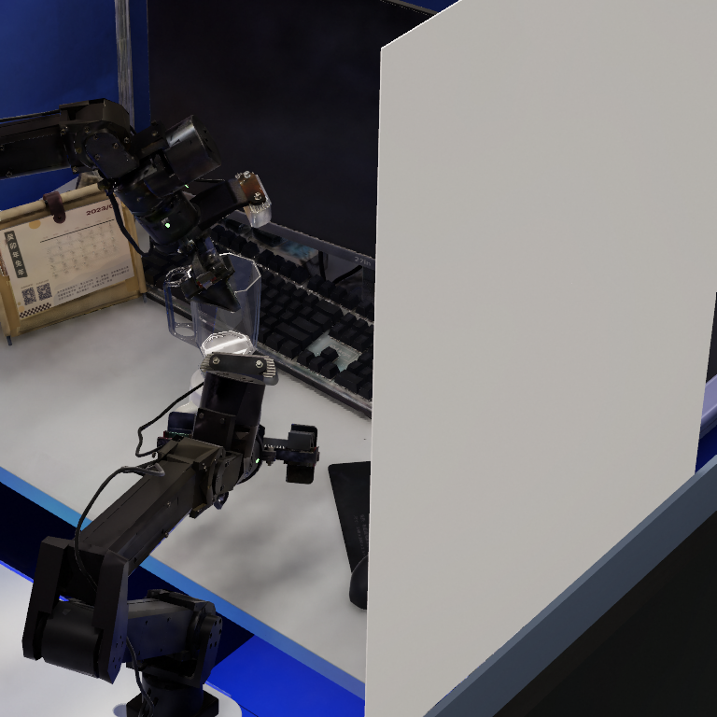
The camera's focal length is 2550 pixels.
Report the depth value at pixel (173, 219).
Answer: 2.71 meters
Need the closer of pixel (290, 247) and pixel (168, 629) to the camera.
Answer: Pixel (168, 629)
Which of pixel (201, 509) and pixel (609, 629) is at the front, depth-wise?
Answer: Pixel (609, 629)
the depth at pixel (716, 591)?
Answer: 2.22 meters
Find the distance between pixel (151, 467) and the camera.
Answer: 2.41 meters
